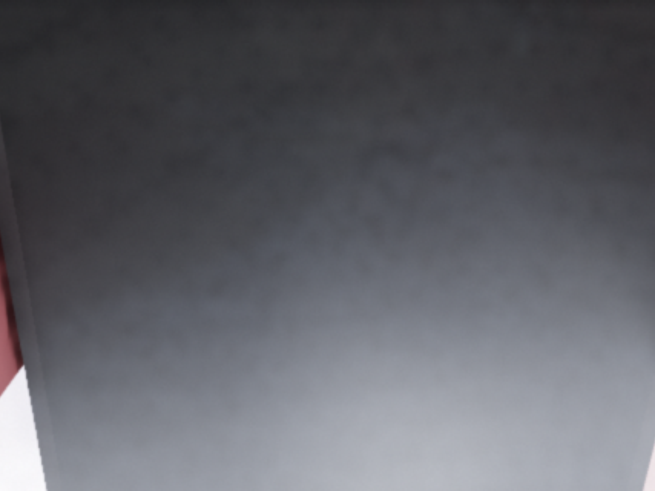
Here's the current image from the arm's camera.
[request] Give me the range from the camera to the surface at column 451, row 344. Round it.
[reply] around 0.07 m
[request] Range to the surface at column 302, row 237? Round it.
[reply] around 0.07 m
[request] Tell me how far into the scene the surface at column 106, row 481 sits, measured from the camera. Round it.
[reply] around 0.08 m
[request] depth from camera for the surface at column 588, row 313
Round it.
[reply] around 0.07 m
